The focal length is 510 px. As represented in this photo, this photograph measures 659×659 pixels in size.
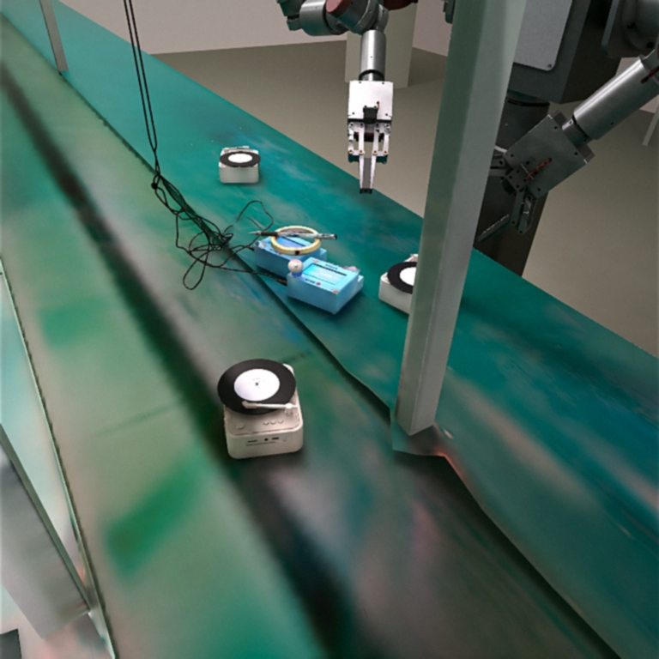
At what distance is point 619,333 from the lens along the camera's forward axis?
2039 millimetres

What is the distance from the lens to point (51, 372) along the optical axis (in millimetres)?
763

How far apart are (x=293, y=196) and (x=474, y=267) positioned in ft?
1.590

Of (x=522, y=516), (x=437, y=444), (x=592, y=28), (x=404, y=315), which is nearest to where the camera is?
(x=522, y=516)

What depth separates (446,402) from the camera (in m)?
0.722

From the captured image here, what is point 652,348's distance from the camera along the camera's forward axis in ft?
6.461

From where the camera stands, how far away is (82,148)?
1503 millimetres

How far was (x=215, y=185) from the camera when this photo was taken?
128.4cm

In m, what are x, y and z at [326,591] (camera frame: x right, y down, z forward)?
(-0.003, 0.270, 0.527)

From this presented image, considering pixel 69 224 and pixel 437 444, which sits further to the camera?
pixel 69 224

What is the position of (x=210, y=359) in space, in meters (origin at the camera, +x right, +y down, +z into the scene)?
(-0.186, 0.046, 0.800)

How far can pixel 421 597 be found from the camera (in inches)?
20.69

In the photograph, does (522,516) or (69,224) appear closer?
(522,516)

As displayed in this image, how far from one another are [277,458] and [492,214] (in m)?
0.863

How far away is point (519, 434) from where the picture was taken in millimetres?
681

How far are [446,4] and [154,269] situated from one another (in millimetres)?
897

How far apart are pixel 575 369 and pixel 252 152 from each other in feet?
3.192

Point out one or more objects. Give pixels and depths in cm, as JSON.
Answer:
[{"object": "grey metal post", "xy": [438, 279], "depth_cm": 52.4}, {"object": "yellow tape roll", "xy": [277, 248], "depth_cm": 93.6}, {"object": "blue tester", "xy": [321, 293], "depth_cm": 86.0}, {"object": "white record player", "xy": [232, 169], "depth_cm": 127.6}]
